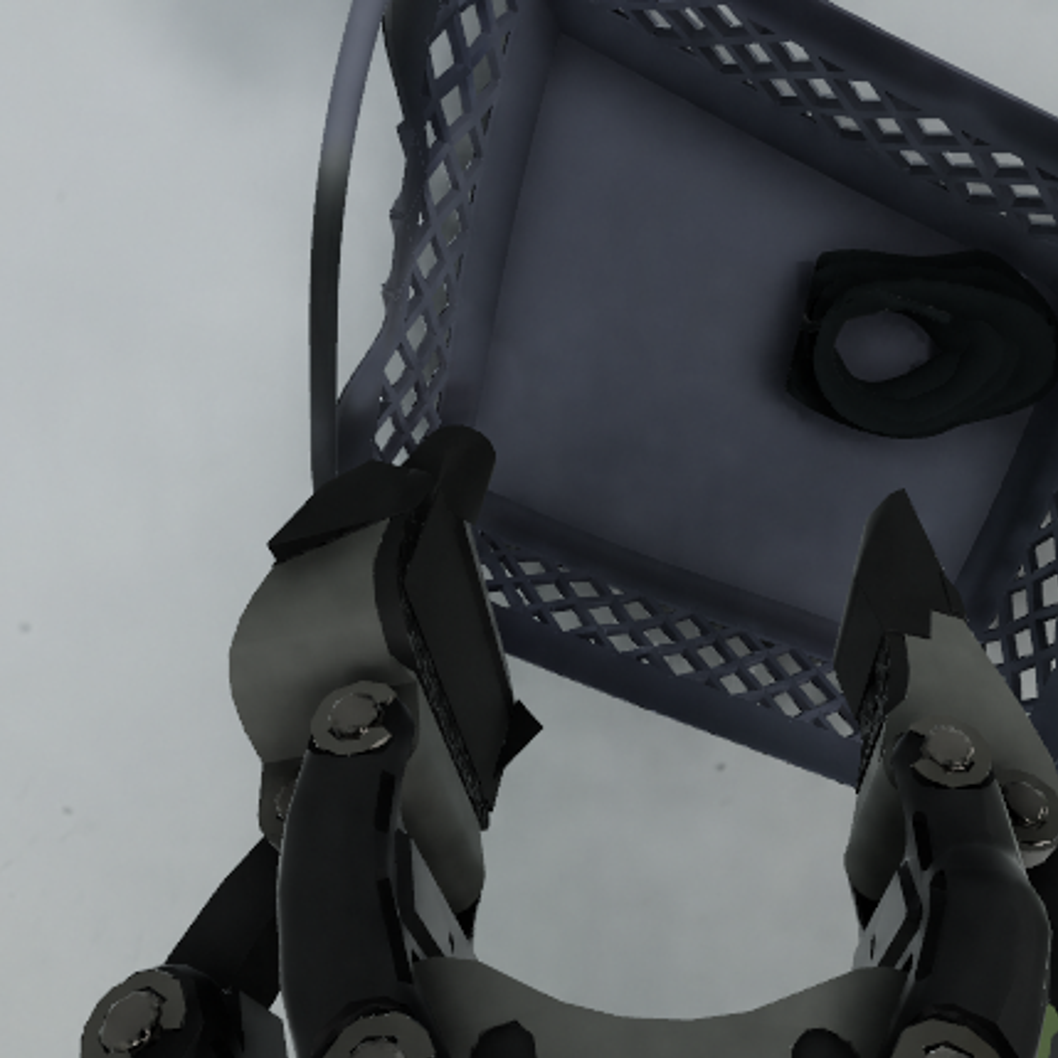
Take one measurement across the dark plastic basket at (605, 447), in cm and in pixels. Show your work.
Physical size ≈ 15.2 cm
Edges: (625, 702), (880, 29)
Apparent size = √((880 − 625)² + (702 − 29)²) = 720 px
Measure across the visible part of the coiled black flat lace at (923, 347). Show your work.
Physical size ≈ 4.8 cm
Edges: (923, 256), (923, 438)
Apparent size = 438 − 256 = 182 px
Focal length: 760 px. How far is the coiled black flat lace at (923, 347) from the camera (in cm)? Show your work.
Depth = focal length × physical size ÷ apparent size = 760 × 4.8 ÷ 182 = 20.0 cm
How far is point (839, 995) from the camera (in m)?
0.064
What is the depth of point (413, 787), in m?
0.083
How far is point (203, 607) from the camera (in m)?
0.271
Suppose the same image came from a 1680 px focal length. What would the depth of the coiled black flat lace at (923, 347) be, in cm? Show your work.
Depth = focal length × physical size ÷ apparent size = 1680 × 4.8 ÷ 182 = 44.3 cm
